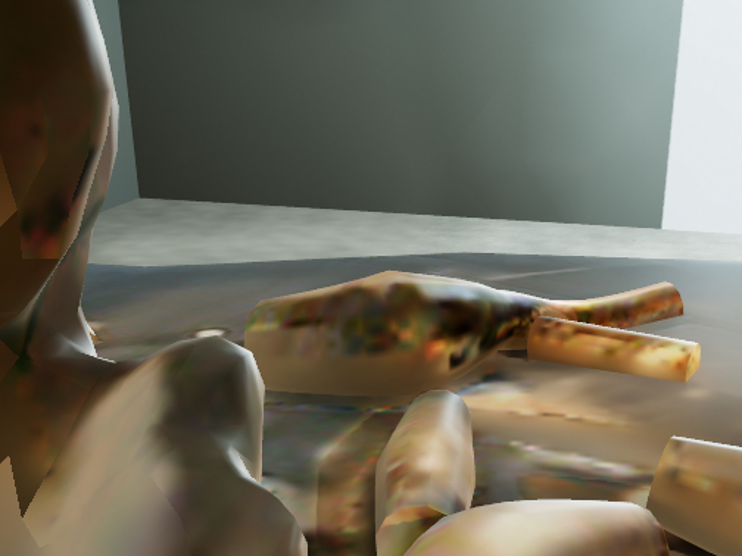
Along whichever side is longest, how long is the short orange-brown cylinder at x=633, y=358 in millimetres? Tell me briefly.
31 millimetres.

